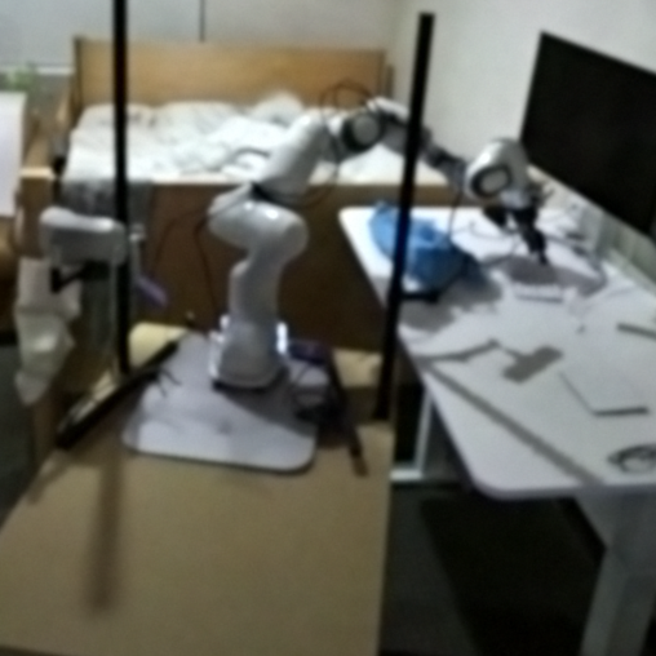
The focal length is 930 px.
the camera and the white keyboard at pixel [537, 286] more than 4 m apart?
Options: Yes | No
No
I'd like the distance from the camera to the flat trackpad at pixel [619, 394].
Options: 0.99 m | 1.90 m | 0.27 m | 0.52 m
1.90 m
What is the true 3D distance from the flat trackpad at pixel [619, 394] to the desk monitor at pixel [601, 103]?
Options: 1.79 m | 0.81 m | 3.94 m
0.81 m
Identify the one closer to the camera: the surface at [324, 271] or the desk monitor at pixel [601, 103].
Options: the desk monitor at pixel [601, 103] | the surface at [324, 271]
the desk monitor at pixel [601, 103]
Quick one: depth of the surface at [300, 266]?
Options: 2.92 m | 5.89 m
2.92 m
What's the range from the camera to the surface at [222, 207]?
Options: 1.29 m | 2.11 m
2.11 m
